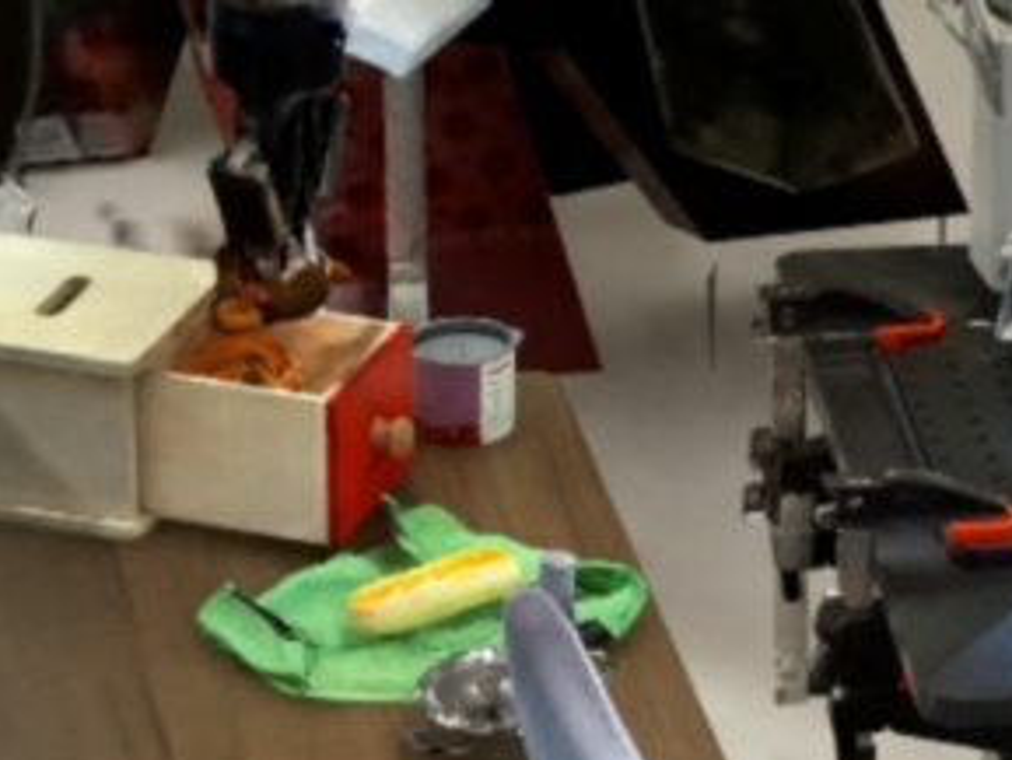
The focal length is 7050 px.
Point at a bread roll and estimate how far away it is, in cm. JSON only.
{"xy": [390, 604], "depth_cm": 380.2}
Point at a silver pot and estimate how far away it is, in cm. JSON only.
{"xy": [481, 751], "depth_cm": 367.5}
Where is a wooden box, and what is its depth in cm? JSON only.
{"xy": [61, 358], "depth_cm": 390.7}
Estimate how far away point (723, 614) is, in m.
5.529
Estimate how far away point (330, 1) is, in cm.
377.7
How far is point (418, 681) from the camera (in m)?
3.712
